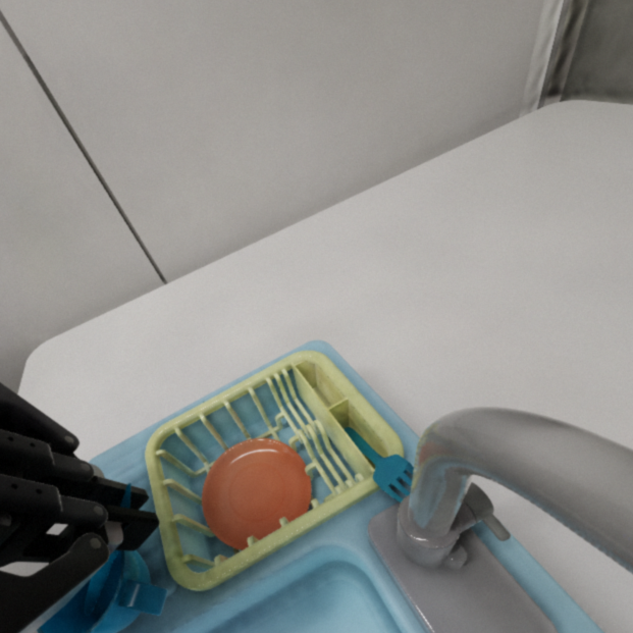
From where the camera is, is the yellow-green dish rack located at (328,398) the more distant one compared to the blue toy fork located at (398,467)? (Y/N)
Y
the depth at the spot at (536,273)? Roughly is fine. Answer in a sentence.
I'd say 50 centimeters.
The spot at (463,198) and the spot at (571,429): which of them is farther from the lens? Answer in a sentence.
I'd go with the spot at (463,198).
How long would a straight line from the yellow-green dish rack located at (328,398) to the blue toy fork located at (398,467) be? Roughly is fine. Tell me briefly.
Looks like 12 centimeters.
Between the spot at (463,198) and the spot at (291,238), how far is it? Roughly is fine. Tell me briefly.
Looks like 30 centimeters.
